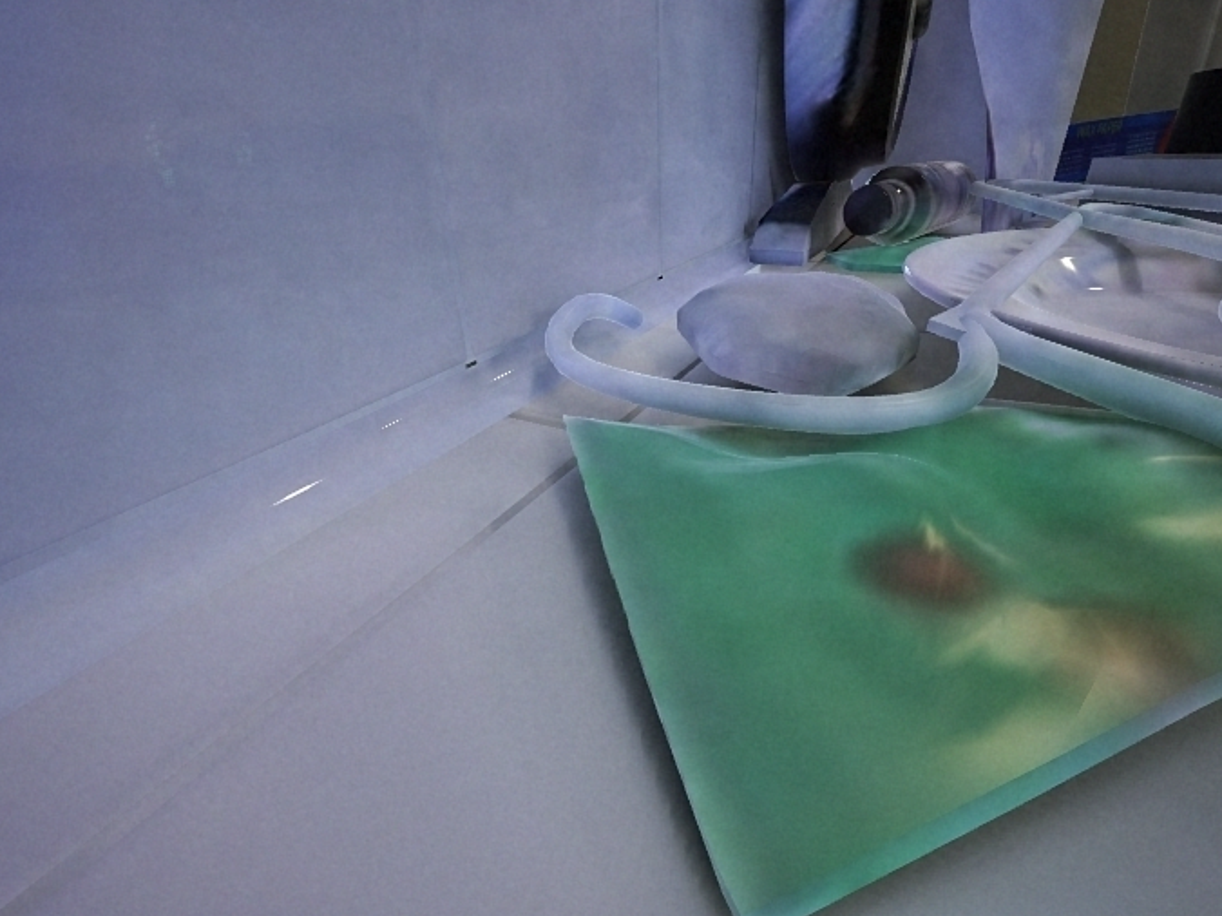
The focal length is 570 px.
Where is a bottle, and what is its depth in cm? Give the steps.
Position in the image: (922, 189)
Edges: (917, 162), (924, 233)
Size in pixels = √((924 - 917)² + (233 - 162)²) = 71 px
Real size ≈ 3.9 cm
Distance from the camera = focal length × real size / size in pixels = 570 × 3.9 / 71 = 31.3 cm
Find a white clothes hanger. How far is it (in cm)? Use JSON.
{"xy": [1221, 422], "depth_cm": 7.8}
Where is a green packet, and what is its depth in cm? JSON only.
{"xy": [1092, 571], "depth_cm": 6.9}
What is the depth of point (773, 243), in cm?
29.7
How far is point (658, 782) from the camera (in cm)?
6.1
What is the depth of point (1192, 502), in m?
0.074
